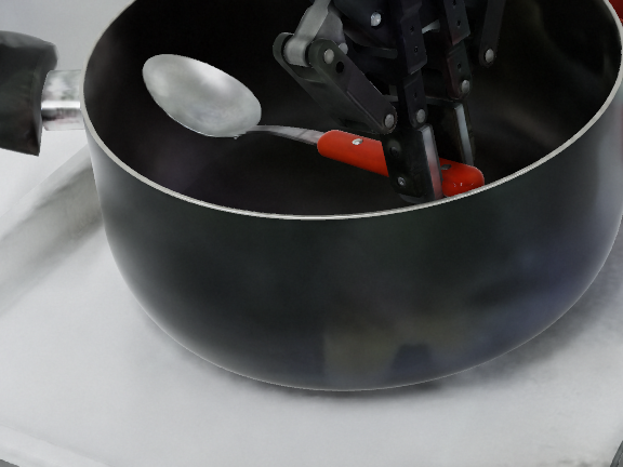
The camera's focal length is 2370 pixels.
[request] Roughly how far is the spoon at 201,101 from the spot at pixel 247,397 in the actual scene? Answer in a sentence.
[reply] The vector from the spoon at 201,101 to the spot at pixel 247,397 has a length of 15.0 cm.
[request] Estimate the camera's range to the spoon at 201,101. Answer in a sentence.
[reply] By my estimate, the spoon at 201,101 is 109.4 cm from the camera.
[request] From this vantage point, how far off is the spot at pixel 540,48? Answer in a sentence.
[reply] The range from the camera to the spot at pixel 540,48 is 113.3 cm.
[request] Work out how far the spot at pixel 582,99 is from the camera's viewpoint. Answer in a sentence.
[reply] In camera coordinates, the spot at pixel 582,99 has a depth of 112.0 cm.
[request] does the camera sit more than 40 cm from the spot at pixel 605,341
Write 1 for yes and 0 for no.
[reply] 1
